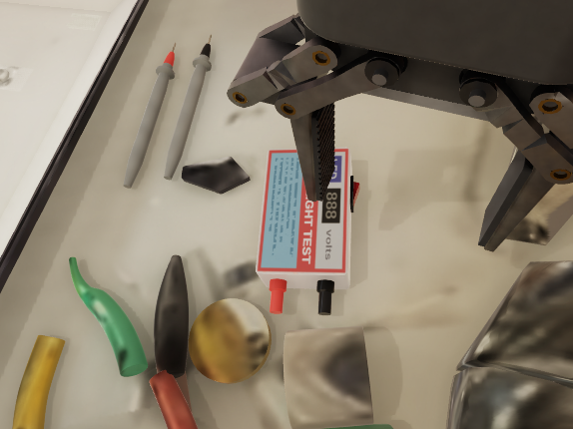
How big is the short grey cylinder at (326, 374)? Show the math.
True size ≈ 5.1 cm
Endpoints: (322, 328), (331, 427)
Apparent size = √((331 − 322)² + (427 − 328)²) = 99 px
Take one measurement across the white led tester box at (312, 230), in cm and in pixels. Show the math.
True size ≈ 5.8 cm
Endpoints: (260, 225), (351, 234)
Apparent size = √((351 − 260)² + (234 − 225)²) = 91 px
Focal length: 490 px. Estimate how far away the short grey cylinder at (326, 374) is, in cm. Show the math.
Distance = focal length × true size ÷ apparent size = 490 × 5.1 ÷ 99 = 25.2 cm
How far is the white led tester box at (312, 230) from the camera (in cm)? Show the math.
Distance = focal length × true size ÷ apparent size = 490 × 5.8 ÷ 91 = 31.2 cm
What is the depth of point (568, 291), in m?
0.263
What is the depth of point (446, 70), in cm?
14.5
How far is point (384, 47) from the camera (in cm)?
13.4
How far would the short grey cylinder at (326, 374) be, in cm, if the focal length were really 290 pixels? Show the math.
Distance = focal length × true size ÷ apparent size = 290 × 5.1 ÷ 99 = 14.9 cm
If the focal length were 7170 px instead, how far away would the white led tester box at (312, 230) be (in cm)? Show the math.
Distance = focal length × true size ÷ apparent size = 7170 × 5.8 ÷ 91 = 457.0 cm
